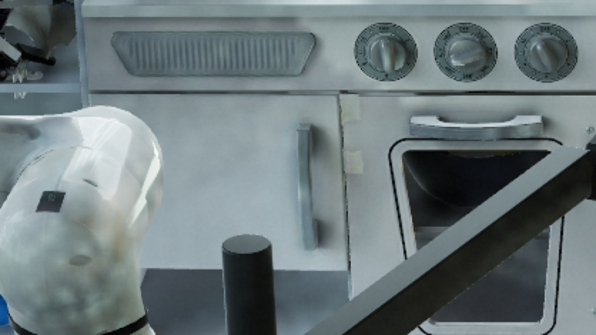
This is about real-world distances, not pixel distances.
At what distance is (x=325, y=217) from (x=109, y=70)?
0.818 ft

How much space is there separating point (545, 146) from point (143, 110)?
38.2 centimetres

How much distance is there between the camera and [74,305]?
305.7cm

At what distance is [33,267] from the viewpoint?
9.975 feet

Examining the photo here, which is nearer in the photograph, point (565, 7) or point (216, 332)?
point (565, 7)

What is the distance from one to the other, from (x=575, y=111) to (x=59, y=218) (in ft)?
2.778

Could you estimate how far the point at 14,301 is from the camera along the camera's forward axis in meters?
3.067

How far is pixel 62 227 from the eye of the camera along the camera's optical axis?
9.970 ft

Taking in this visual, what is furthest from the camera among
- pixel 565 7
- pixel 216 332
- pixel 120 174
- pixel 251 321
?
pixel 216 332

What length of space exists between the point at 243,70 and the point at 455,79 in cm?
20.0

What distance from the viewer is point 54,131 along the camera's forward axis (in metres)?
3.166

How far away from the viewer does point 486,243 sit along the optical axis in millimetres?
2854

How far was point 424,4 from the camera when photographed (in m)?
3.733

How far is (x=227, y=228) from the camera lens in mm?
3856

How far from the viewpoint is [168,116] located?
3.817 m

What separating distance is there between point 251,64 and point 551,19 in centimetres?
28.6

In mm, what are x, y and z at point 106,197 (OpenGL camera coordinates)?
(-146, -23, -3079)

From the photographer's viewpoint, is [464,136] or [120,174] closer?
[120,174]

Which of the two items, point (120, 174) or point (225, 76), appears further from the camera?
point (225, 76)

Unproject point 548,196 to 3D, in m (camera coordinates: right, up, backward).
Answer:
(0.181, -0.021, -2.922)

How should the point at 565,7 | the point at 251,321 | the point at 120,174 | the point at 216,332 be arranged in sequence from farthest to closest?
the point at 216,332, the point at 565,7, the point at 120,174, the point at 251,321

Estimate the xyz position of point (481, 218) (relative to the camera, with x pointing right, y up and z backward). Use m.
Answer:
(0.130, -0.036, -2.866)

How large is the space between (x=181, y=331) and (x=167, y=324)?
0.023m
